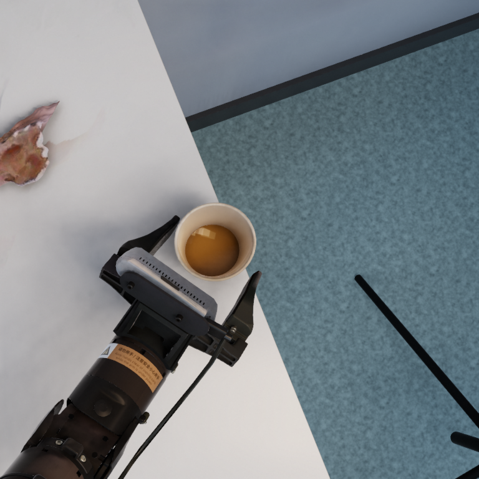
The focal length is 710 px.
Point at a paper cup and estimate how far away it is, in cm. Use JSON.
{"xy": [197, 243], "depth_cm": 72.0}
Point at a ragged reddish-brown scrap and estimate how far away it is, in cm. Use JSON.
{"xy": [29, 158], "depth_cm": 71.7}
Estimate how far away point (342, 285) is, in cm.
151.1
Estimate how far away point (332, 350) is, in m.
1.489
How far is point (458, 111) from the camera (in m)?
1.592
